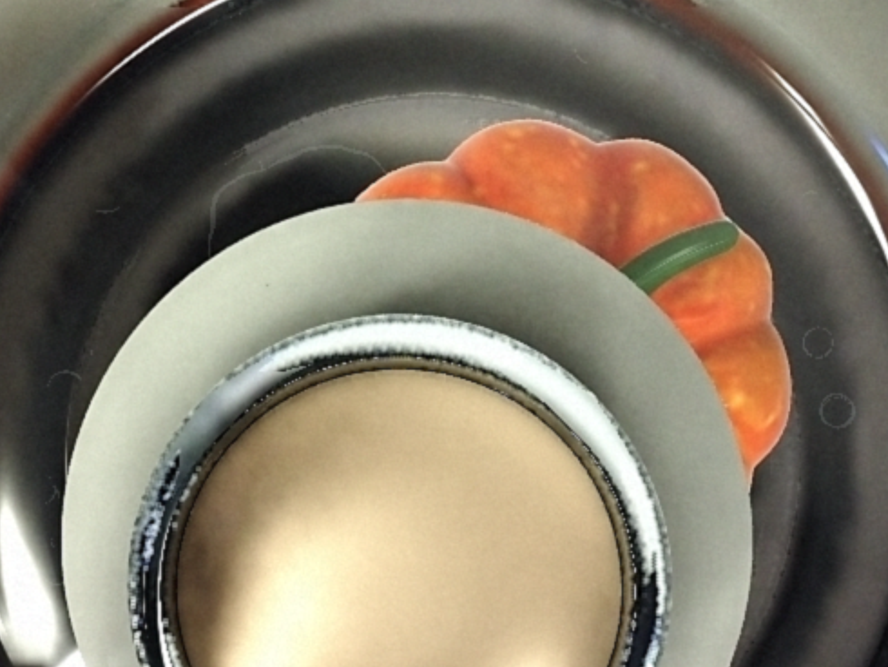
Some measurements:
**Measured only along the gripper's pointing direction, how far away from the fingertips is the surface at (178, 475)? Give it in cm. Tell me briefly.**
Around 0.8 cm forward.

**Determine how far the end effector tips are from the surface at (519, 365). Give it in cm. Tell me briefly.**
My estimate: 2.4 cm.

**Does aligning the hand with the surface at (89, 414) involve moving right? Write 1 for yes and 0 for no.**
0

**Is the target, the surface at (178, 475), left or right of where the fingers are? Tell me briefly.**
I'd say left.

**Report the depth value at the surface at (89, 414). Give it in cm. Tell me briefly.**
About 14.1 cm from the camera.

